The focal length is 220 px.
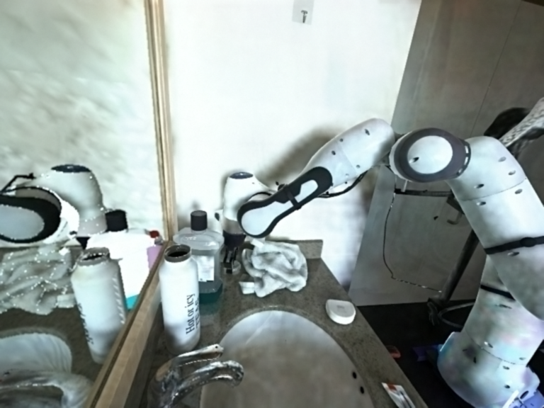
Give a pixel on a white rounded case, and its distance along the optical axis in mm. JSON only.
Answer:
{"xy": [345, 308], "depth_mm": 630}

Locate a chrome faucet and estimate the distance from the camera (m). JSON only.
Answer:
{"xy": [163, 381], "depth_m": 0.360}

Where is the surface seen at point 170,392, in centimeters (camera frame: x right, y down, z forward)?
(-17.0, 31.6, 36.9)

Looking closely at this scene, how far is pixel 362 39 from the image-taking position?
67.5 cm

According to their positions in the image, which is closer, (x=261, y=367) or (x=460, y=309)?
(x=261, y=367)

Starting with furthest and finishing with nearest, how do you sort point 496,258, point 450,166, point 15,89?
point 496,258 > point 450,166 > point 15,89

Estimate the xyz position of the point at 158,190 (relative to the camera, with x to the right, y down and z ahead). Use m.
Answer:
(-0.284, -0.033, 0.551)

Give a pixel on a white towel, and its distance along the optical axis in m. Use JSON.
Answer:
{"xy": [265, 270], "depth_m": 0.690}

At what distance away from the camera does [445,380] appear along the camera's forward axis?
555 millimetres

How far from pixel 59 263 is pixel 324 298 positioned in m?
0.653

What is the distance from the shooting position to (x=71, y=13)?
232mm

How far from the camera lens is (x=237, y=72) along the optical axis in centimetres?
64.2

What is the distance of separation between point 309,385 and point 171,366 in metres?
0.385

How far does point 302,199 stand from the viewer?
0.511m

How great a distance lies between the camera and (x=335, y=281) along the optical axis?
0.779 meters

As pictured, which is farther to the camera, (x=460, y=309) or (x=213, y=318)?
(x=460, y=309)

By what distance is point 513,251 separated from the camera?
0.410 meters

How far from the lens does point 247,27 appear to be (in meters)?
0.610

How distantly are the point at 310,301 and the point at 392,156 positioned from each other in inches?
18.57

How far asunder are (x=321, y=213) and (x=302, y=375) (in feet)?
1.678

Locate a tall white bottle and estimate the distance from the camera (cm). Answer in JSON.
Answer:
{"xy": [181, 315], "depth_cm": 44.7}
